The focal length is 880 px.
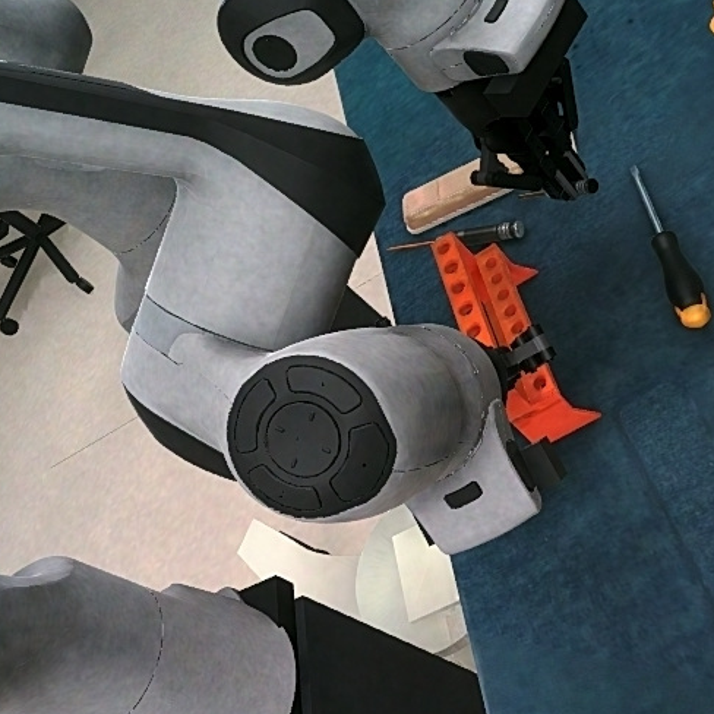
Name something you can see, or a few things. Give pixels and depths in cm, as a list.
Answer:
- pink case (422, 205): 92.5 cm
- black handled screwdriver (686, 283): 69.1 cm
- orange holder (487, 268): 77.9 cm

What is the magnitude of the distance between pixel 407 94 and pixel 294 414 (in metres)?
0.80

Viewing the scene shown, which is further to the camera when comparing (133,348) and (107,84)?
(133,348)

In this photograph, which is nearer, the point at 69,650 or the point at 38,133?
the point at 38,133

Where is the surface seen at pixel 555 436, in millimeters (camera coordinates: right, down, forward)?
(163, 65, 724)

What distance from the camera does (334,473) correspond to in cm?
36.1

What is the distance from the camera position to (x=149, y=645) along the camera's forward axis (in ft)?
2.13

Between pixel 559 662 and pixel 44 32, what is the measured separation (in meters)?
0.71

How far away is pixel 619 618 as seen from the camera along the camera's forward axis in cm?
63.1

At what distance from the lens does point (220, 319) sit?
0.41m

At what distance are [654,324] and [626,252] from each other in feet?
0.27

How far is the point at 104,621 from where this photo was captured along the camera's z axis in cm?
62.0

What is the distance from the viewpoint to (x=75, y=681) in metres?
0.60

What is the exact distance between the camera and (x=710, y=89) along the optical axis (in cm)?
80.4

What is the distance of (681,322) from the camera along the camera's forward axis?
0.71 m

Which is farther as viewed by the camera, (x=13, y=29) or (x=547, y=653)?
(x=13, y=29)

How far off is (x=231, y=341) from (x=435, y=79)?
30.6cm

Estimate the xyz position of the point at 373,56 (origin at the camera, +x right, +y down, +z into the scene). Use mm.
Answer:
(22, -402, 1161)
